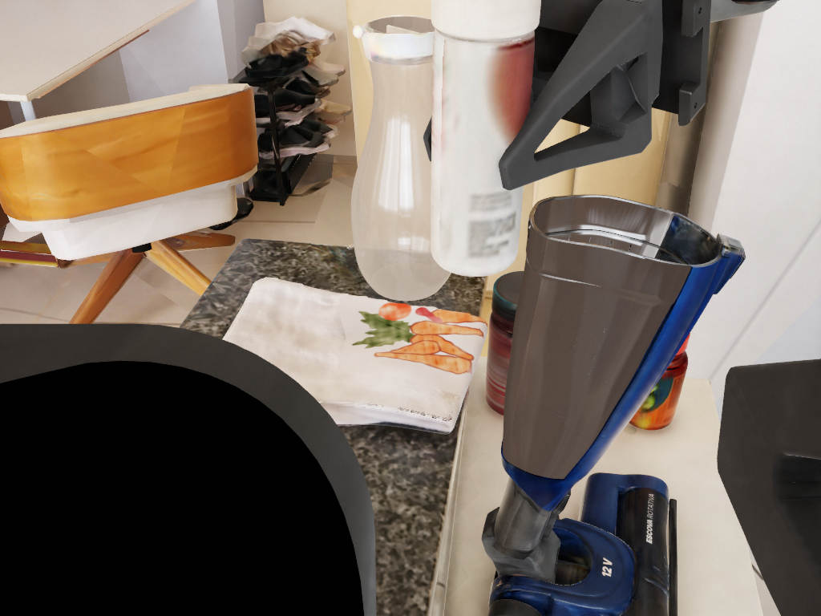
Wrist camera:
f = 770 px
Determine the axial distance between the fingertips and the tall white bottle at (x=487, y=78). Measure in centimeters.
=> 19.7 cm
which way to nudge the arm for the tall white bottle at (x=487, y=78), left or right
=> right
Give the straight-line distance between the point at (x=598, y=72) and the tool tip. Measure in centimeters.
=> 23.4 cm
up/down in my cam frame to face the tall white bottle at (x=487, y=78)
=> up
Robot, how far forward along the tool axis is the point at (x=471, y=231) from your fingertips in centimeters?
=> 21.9 cm
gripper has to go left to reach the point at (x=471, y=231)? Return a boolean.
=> false
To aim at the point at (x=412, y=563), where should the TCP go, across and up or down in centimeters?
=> right: 0.6 cm, down: 23.2 cm
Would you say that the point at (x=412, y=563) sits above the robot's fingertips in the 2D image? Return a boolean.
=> false
